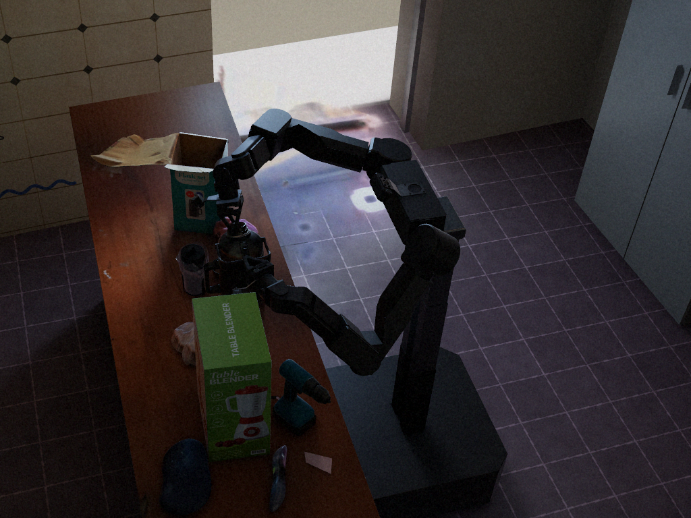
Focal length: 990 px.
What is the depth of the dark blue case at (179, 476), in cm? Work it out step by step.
True size: about 12.5 cm
Edge pixels: (162, 475), (211, 478)
Apparent size = sqrt((211 - 162)^2 + (478 - 475)^2) = 49 px
Depth = focal length * true size / apparent size = 990 * 12.5 / 49 = 252.6 cm
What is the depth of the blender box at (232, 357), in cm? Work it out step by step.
True size: about 44.5 cm
Edge pixels: (227, 294), (241, 457)
Apparent size = sqrt((241 - 227)^2 + (457 - 294)^2) = 164 px
Depth = focal length * true size / apparent size = 990 * 44.5 / 164 = 268.6 cm
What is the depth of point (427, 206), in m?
2.84
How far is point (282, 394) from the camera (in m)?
2.79
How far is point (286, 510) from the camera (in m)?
2.53
